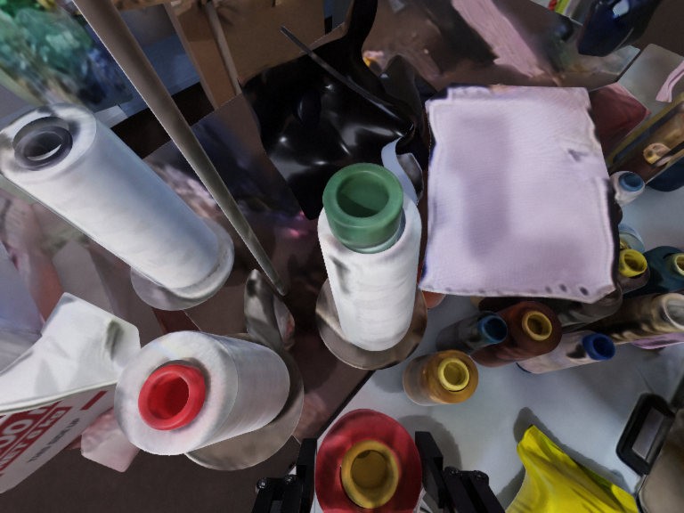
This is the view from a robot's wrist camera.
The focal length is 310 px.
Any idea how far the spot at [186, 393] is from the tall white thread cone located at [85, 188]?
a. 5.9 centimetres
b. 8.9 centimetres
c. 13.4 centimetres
c. 13.4 centimetres
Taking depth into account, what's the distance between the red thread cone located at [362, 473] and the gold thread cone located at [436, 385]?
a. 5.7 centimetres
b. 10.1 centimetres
b. 10.1 centimetres
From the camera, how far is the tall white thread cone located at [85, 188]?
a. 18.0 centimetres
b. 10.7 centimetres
a. 18.0 centimetres
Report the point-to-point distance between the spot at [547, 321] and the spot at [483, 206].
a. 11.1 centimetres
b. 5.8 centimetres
a. 11.1 centimetres
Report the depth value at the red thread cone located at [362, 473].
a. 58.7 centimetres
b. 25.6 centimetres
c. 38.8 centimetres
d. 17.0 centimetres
d. 17.0 centimetres
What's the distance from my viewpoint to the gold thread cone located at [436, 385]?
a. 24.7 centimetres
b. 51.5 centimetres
a. 24.7 centimetres
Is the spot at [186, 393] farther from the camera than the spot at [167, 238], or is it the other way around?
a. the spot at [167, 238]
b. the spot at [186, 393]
a. the spot at [167, 238]
